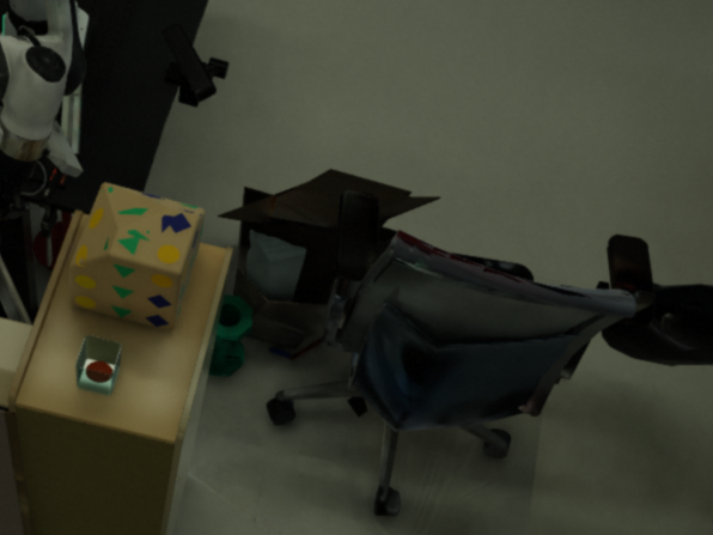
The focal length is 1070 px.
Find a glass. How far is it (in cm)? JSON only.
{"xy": [109, 350], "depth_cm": 169.1}
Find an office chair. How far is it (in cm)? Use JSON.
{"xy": [459, 338], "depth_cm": 228.5}
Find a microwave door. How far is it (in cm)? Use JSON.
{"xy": [1, 277], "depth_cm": 185.6}
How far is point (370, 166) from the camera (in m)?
3.330
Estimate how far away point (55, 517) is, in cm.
208.6
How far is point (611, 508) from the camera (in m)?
2.863
